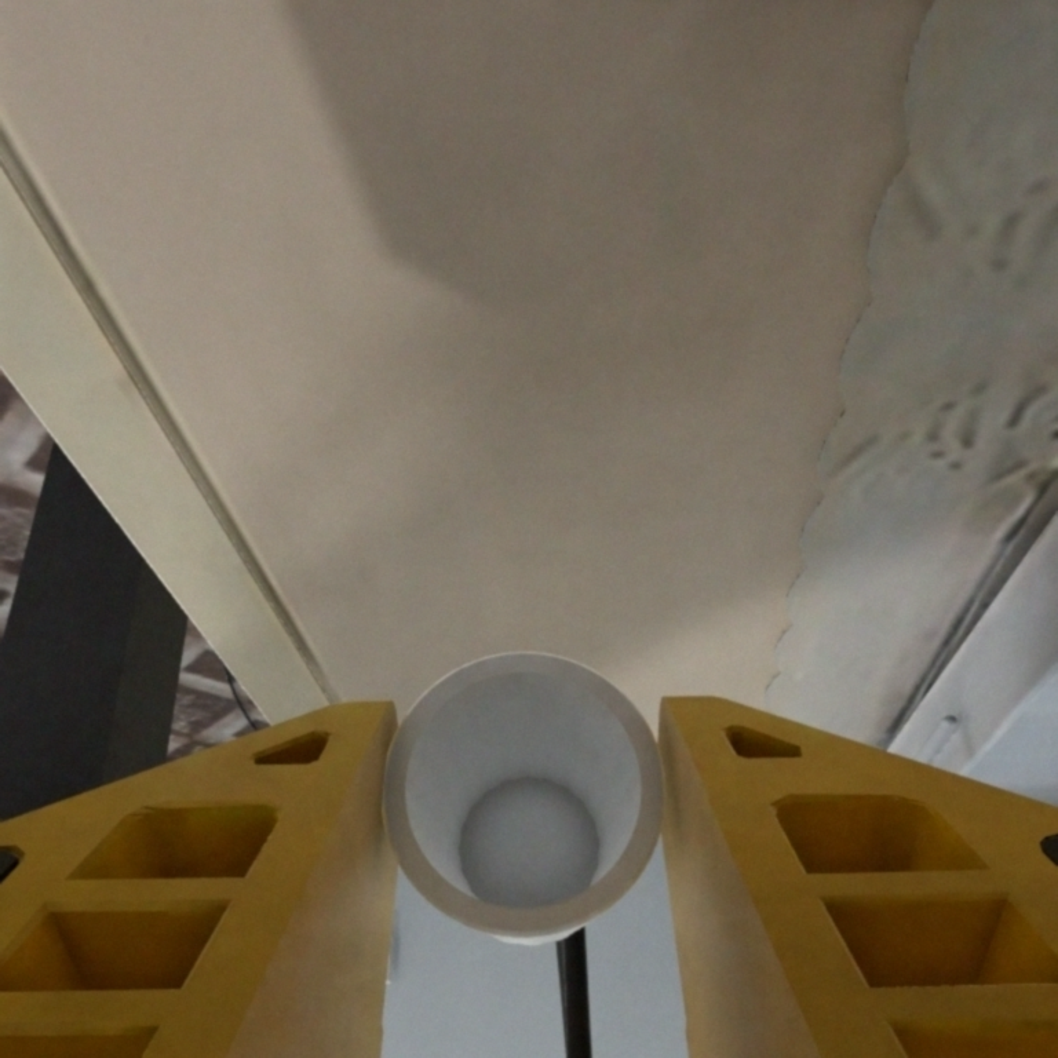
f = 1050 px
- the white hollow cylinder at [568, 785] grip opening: 2.5 cm
